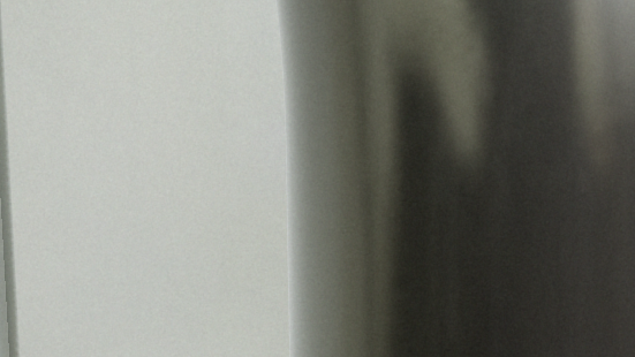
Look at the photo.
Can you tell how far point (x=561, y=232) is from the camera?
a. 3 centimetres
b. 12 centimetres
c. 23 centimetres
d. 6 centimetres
d
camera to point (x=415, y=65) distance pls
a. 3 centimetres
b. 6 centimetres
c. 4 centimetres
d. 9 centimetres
b
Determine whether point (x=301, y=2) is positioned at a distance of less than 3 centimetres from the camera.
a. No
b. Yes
a
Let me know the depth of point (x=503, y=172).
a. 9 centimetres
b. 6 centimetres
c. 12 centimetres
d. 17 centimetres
b
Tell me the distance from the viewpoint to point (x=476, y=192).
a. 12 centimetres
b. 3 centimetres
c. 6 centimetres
c
